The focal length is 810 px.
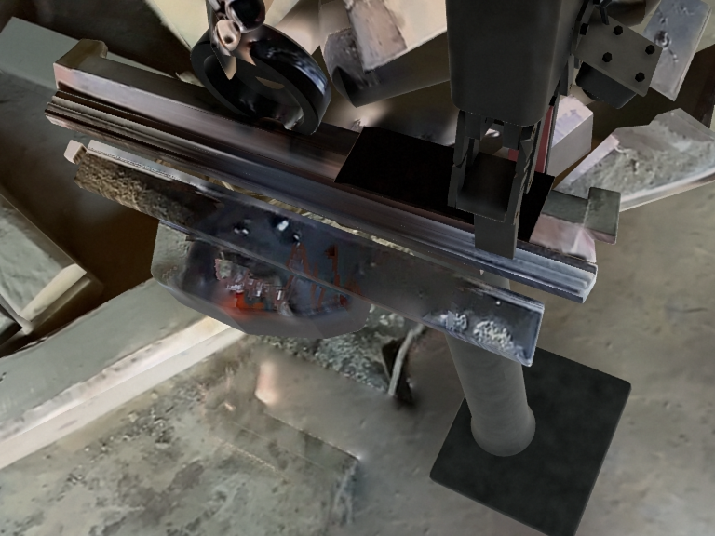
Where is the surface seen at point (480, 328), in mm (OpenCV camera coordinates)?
(85, 41, 559)

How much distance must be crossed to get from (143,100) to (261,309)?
0.188 metres

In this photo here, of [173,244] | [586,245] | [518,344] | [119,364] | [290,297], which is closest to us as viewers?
[586,245]

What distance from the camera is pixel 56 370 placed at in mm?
1654

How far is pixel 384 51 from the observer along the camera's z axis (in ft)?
1.777

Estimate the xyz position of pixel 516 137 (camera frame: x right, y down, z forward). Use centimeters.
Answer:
(6.7, -5.5, 34.3)

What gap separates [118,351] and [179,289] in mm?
1062

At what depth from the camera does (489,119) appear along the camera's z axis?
1.178 ft

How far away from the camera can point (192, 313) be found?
1.648m

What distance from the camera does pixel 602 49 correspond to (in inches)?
13.19

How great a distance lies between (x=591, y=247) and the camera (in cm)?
50.6

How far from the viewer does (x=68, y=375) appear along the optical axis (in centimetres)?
164.4

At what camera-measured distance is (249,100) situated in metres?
0.596

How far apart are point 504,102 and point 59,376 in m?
1.509

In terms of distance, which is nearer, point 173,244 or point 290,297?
point 290,297

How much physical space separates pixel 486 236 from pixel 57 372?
1.404m

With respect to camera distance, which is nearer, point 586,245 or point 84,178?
point 586,245
